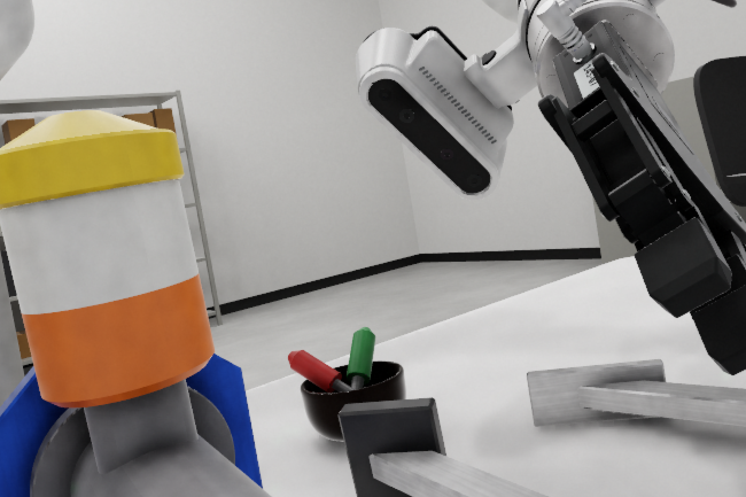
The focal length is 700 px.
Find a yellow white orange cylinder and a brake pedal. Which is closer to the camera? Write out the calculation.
Yellow white orange cylinder: at (118, 279), depth ≈ 10.2 cm
Brake pedal: at (389, 444), depth ≈ 24.1 cm
Depths: 10.2 < 24.1
Answer: yellow white orange cylinder
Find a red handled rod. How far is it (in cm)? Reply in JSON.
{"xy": [320, 377], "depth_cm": 33.8}
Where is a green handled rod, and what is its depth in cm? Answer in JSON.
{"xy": [366, 341], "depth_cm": 35.9}
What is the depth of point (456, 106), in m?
0.34
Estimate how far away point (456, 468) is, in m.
0.22
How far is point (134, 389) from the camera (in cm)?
10.3
